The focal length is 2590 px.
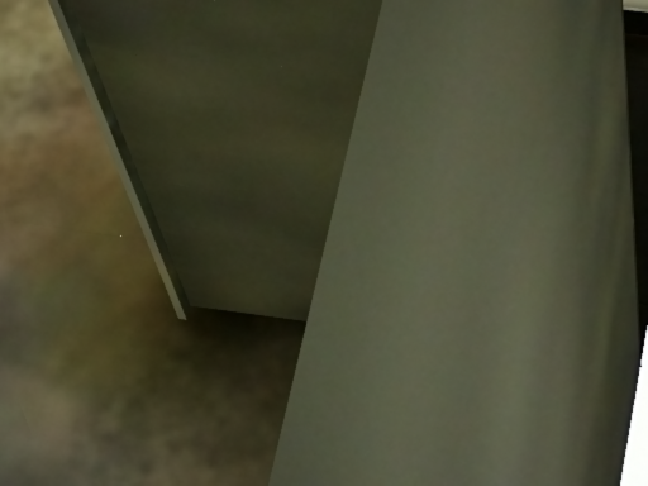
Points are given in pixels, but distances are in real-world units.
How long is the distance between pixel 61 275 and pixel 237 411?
1.395ft

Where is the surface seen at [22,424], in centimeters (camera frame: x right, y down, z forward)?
(-51.7, 31.1, 444.4)

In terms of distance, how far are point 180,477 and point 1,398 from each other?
35.7 cm

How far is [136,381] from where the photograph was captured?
4.454 metres

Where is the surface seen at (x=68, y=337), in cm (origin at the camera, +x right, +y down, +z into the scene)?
(-44.3, 16.4, 451.1)

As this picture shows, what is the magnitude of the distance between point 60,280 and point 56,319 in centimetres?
7.7

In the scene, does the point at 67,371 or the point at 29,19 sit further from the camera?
the point at 29,19

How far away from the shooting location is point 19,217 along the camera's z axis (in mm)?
4638

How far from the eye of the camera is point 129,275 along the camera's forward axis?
4.553 m

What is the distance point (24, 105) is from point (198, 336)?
1.941ft

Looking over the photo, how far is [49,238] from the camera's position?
4609mm

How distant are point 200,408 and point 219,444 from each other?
0.078 meters

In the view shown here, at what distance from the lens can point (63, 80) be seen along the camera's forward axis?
476.2 cm

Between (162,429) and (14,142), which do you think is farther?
(14,142)

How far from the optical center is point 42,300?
179.22 inches

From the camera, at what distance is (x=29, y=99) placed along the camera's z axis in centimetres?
475.2

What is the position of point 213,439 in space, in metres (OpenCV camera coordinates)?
(-0.187, 0.333, 4.384)

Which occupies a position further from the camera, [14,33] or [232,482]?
[14,33]

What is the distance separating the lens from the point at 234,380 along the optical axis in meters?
4.431

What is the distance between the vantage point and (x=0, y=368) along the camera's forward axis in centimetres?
450.0

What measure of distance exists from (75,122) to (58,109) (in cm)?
4.3
